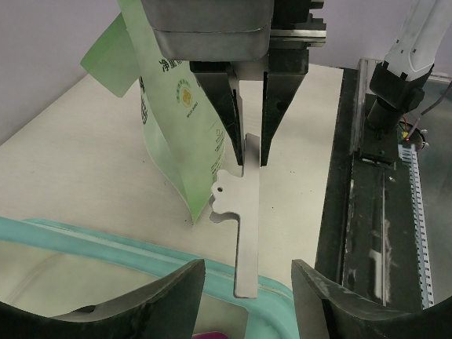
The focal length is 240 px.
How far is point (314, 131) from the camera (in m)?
0.55
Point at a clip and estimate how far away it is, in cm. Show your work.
Position in the image: (225, 194)
Opposite edges: (210, 215), (258, 216)
Span in pixels = sqrt((258 - 210)^2 + (216 - 215)^2) = 48 px
Actual span ≈ 4.1 cm
Distance from the camera = focal length * actual span / span in pixels = 240 * 4.1 / 48 = 20.5 cm
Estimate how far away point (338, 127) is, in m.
0.58
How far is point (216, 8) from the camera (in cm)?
7.2
